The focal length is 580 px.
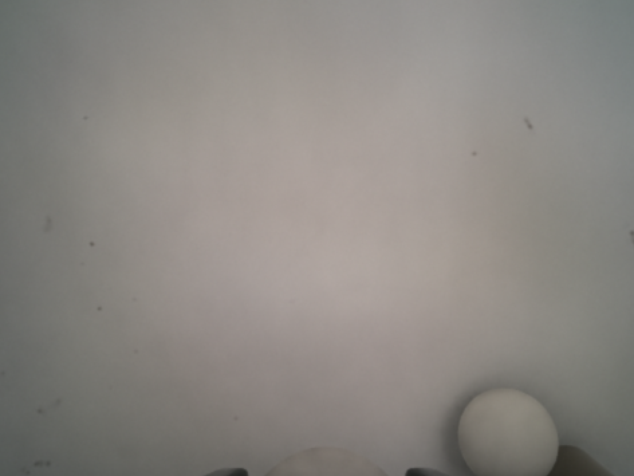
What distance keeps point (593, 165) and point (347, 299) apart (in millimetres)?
118

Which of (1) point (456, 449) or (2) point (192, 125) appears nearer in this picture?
(2) point (192, 125)

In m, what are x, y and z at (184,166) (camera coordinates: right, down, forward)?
(-0.056, -0.030, 0.243)

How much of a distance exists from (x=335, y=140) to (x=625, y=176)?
0.403 feet

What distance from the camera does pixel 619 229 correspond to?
0.246 meters

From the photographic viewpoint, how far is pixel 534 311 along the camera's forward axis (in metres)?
0.255

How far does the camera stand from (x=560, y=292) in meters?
0.253

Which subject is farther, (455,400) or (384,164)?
(455,400)

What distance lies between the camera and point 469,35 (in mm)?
229

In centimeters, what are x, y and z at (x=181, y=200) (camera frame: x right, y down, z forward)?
(-5.7, -1.6, 24.7)

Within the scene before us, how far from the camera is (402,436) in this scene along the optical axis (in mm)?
270

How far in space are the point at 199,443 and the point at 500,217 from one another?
0.171 m

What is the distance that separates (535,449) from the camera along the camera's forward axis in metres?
0.226

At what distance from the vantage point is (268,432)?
10.64 inches

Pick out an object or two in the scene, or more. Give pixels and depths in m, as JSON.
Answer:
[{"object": "white table tennis ball", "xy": [519, 456], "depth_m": 0.226}]

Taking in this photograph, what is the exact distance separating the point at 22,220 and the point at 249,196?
0.098 metres

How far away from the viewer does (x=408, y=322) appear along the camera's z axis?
25.7 cm

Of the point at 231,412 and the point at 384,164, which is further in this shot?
the point at 231,412
